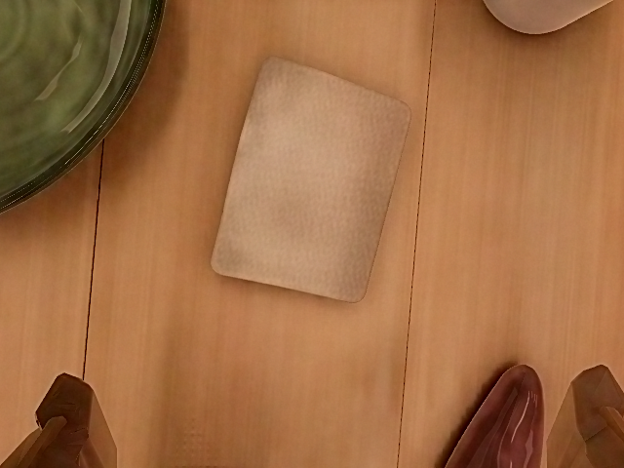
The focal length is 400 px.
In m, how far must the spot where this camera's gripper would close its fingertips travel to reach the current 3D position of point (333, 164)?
0.108

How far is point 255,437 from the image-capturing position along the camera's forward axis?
200mm

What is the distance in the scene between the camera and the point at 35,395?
196 millimetres

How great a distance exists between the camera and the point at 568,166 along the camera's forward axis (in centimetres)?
20.5

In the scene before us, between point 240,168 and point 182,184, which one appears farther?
point 182,184

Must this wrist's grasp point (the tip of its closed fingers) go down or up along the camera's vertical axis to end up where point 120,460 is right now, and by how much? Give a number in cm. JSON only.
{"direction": "down", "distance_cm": 6.9}

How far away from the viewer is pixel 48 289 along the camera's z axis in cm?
19.6

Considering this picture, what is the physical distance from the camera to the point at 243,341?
7.84 inches

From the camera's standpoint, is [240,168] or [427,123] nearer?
[240,168]

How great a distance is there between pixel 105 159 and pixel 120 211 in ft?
0.085

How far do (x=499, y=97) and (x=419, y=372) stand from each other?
0.149 m

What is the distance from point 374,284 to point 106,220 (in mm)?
135

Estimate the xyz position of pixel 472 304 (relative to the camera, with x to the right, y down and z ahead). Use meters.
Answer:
(0.084, 0.037, 0.204)

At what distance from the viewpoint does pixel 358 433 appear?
20.1 centimetres

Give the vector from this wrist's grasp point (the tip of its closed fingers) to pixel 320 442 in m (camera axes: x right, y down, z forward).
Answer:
(0.000, 0.065, 0.105)

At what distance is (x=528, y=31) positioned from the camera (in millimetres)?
200

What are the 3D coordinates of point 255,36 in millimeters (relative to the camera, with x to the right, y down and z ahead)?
(-28, -98, 199)

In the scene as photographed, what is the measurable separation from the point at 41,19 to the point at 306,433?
232 mm

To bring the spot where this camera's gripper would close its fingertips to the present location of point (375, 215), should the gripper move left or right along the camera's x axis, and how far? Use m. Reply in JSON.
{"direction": "right", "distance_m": 0.024}

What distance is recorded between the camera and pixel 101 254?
19.7 cm

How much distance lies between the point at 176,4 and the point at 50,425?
0.193 meters

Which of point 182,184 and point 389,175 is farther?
point 182,184

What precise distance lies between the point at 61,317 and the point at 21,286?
0.93 inches

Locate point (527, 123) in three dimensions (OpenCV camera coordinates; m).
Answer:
(0.114, -0.058, 0.204)

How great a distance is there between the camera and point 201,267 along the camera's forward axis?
0.651 feet
